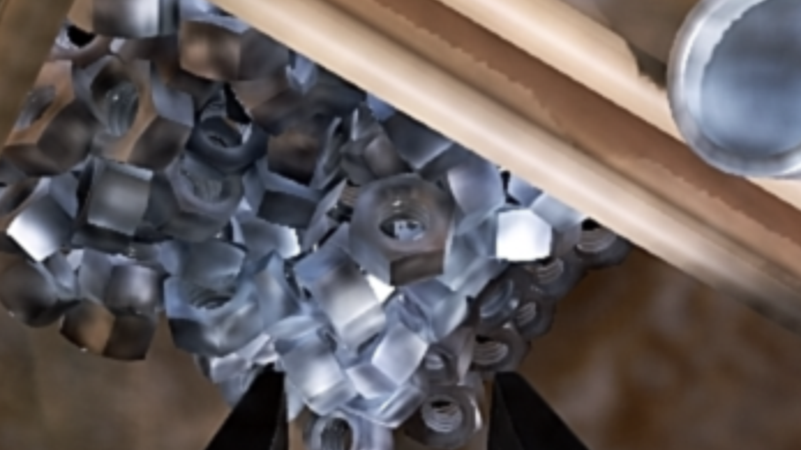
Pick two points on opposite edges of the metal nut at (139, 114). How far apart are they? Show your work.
Physical size: about 1.4 cm
Edges: (127, 164), (152, 62)
Apparent size = sqrt((152 - 127)^2 + (164 - 62)^2) = 105 px
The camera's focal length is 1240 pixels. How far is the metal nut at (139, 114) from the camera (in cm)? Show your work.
Distance = focal length * physical size / apparent size = 1240 * 1.4 / 105 = 16.5 cm
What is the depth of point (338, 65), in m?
0.081
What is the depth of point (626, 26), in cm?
8.5
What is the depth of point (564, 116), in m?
0.090
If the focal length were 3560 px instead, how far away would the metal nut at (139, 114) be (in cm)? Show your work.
Distance = focal length * physical size / apparent size = 3560 * 1.4 / 105 = 47.5 cm
